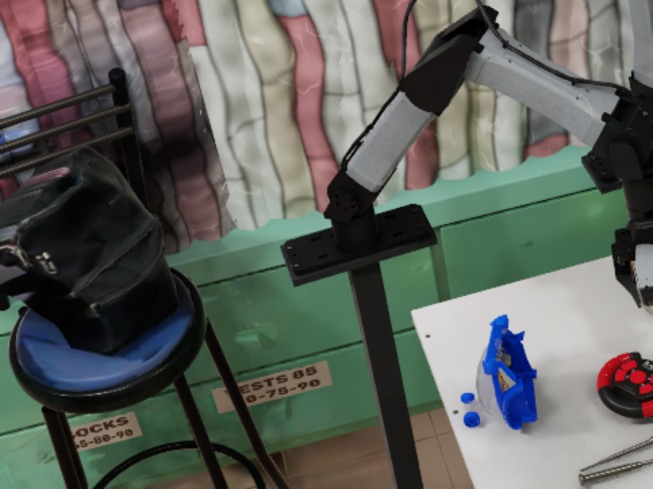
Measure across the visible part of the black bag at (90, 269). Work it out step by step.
Actual size ~ 31.8 cm
Opposite edges: (21, 185), (144, 333)
Size in pixels = sqrt((144 - 21)**2 + (333 - 185)**2) = 192 px
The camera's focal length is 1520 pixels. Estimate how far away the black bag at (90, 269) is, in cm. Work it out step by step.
Depth = focal length * actual size / size in pixels = 1520 * 31.8 / 192 = 251.8 cm
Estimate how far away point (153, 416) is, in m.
2.978
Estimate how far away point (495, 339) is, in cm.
179.6
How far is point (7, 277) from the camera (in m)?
2.303
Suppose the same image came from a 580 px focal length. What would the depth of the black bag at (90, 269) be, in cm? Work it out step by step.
Depth = focal length * actual size / size in pixels = 580 * 31.8 / 192 = 96.1 cm
